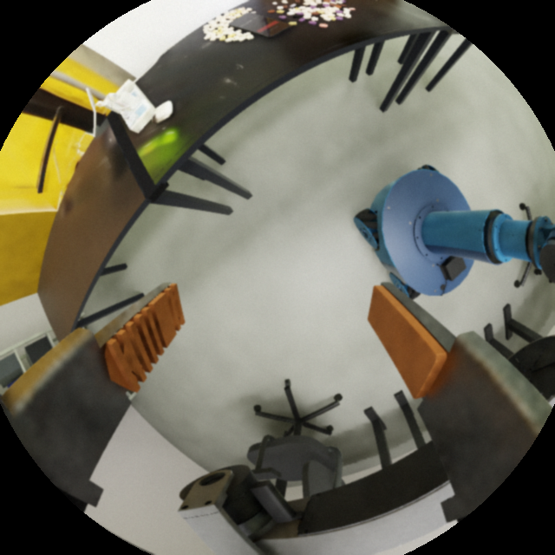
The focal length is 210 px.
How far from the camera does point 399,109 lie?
31.77 inches

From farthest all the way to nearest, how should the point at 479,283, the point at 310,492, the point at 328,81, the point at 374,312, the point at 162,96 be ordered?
1. the point at 479,283
2. the point at 328,81
3. the point at 310,492
4. the point at 162,96
5. the point at 374,312

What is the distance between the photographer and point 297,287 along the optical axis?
113.0 centimetres

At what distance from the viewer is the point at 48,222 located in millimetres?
432

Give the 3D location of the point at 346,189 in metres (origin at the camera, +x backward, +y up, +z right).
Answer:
(-0.980, 0.454, 0.356)

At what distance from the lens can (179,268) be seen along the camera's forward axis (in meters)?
1.22

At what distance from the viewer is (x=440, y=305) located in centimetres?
101.6

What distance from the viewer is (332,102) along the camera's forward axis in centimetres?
87.0

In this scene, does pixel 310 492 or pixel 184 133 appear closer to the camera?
pixel 184 133

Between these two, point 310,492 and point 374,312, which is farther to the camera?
point 310,492

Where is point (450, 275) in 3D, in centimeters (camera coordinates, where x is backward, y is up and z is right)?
(-70.0, 0.9, 75.5)

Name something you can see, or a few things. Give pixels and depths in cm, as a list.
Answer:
- white rounded gadget [166, 107]: 30.3 cm
- white power strip [141, 120]: 31.7 cm

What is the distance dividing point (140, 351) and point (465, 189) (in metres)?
1.53

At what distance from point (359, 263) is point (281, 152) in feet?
2.38

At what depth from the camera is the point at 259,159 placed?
1011 mm

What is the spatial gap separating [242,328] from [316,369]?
537 mm

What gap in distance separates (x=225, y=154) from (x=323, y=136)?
0.55 metres

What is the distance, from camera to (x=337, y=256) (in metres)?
1.06
